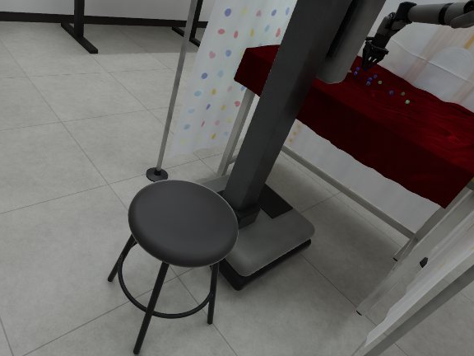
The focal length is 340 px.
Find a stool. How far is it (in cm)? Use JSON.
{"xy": [184, 218], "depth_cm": 94.0}
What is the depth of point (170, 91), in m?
2.659
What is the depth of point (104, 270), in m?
1.288
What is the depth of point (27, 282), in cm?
118.2
